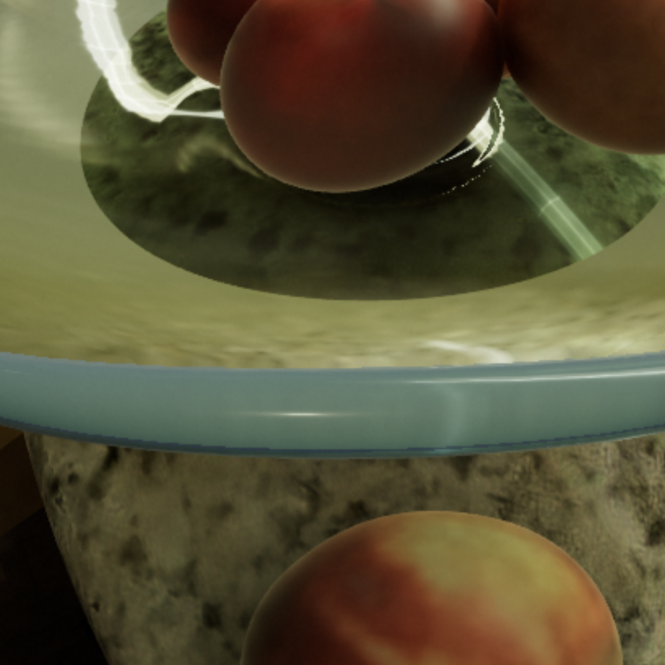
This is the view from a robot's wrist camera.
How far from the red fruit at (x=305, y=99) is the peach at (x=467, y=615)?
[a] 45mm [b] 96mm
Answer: [b]
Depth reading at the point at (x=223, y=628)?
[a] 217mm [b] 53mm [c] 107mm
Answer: [c]
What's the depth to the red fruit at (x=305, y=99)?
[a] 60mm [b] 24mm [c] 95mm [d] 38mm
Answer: [c]
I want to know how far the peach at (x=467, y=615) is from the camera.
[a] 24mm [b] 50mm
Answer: [b]
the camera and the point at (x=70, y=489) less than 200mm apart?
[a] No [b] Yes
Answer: [b]
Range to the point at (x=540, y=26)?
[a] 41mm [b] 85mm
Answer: [b]
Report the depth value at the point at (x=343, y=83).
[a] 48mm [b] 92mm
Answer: [b]
